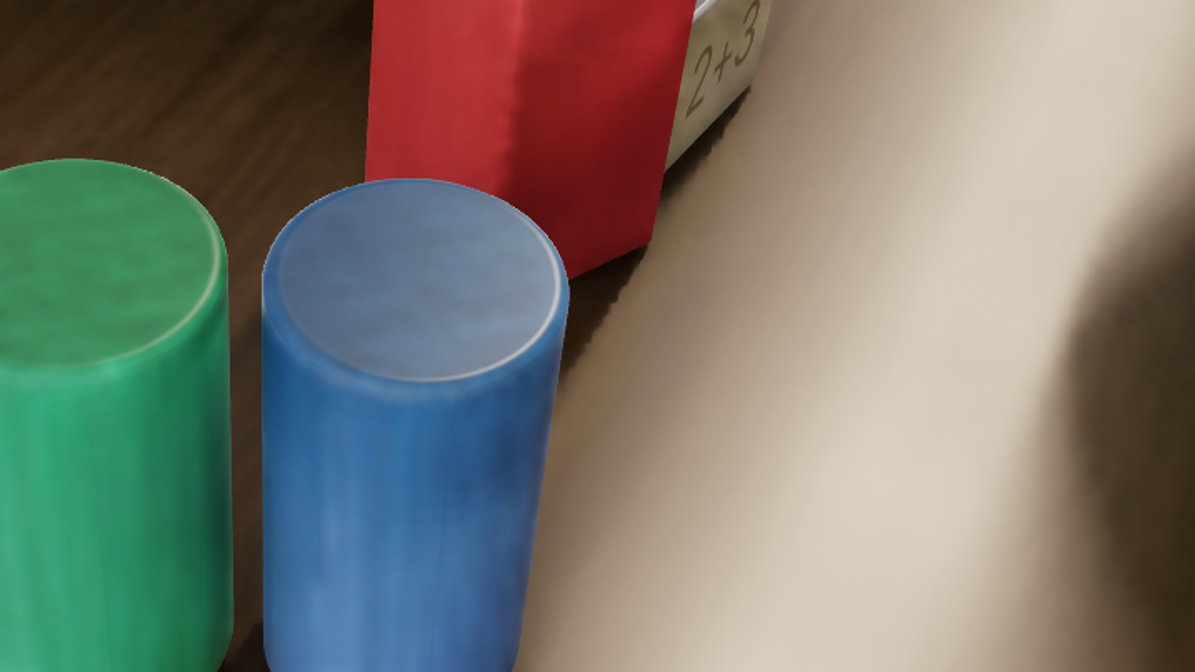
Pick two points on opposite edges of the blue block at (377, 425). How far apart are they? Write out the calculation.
Real size ≈ 2.8 cm
Opposite edges: (261, 425), (551, 425)
Size in the image = 551 - 261 = 290 px
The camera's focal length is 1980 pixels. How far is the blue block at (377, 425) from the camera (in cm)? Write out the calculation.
Depth = focal length * real size / size in the image = 1980 * 2.8 / 290 = 19.1 cm
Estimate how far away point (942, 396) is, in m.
0.272
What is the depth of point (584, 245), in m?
0.271
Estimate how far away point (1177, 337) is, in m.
0.290
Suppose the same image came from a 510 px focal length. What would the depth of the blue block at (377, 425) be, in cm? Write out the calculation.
Depth = focal length * real size / size in the image = 510 * 2.8 / 290 = 4.9 cm
